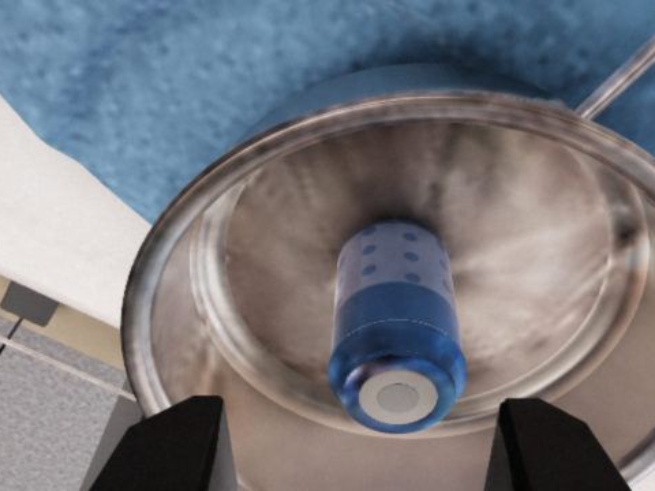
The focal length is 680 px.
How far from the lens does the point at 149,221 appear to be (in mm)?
141

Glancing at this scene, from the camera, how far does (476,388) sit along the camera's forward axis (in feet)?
0.50

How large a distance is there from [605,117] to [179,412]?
0.274 feet

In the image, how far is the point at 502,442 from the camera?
0.09 meters

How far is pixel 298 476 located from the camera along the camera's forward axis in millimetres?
141

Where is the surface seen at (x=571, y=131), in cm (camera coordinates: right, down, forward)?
(3.1, -1.4, 8.5)

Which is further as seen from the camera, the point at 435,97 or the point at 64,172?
the point at 64,172

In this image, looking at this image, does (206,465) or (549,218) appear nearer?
(206,465)

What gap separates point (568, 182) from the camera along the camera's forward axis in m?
0.12

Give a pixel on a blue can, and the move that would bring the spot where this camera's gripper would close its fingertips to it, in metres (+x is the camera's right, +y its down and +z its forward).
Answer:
[377, 323], offset (0.003, -0.016, 0.003)

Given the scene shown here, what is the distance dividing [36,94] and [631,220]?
10.8cm

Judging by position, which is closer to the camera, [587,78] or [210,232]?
[587,78]

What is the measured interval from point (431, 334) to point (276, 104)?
5.0 cm

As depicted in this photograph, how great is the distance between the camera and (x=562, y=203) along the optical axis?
0.12 meters

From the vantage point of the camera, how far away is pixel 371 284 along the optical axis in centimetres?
11.1

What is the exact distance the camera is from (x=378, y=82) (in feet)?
0.34

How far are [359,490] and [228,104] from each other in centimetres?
8.4

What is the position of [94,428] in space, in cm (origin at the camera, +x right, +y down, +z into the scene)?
(-38.9, 30.7, 116.1)
